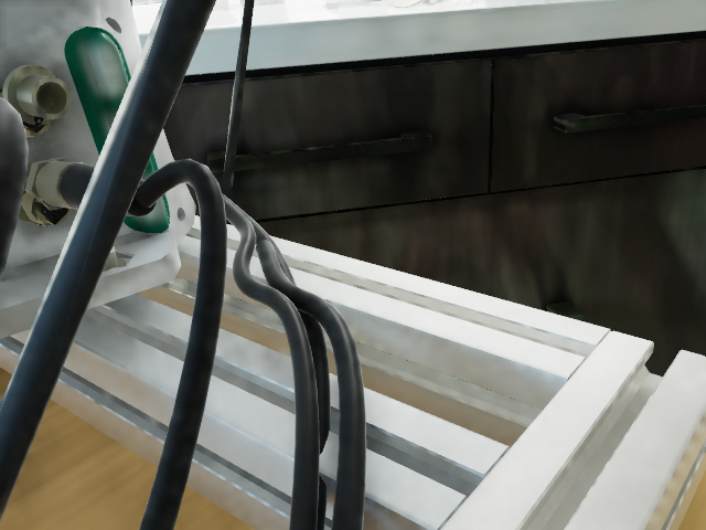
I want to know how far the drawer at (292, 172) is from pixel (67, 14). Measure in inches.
18.1
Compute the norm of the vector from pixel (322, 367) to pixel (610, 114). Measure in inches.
23.4
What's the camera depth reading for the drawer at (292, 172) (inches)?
26.9
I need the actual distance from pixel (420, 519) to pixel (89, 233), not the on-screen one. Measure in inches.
4.5
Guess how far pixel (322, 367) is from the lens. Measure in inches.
8.3
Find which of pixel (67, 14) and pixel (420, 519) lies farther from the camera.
pixel (67, 14)
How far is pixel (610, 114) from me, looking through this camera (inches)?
27.6
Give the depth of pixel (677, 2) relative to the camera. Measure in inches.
27.2
